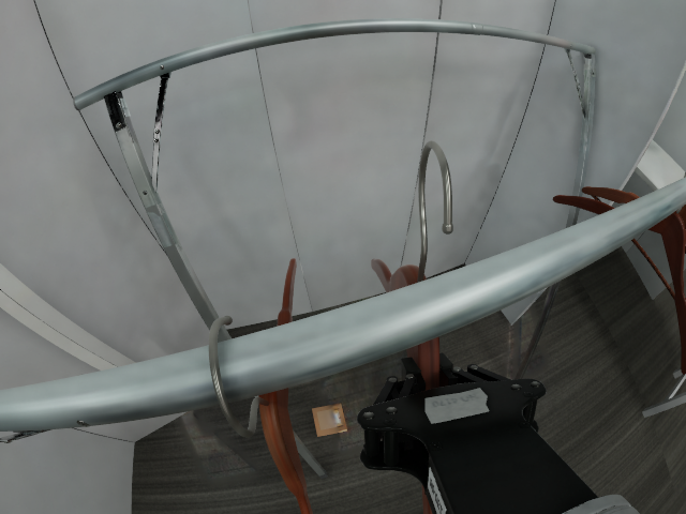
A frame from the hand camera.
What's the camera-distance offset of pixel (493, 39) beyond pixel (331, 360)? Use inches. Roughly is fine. About 20 inches
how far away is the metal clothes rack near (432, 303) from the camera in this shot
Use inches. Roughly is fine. About 5 inches
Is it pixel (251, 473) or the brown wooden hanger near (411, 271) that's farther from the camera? Pixel (251, 473)
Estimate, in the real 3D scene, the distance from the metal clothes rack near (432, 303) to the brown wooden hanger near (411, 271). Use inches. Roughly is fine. About 3 inches
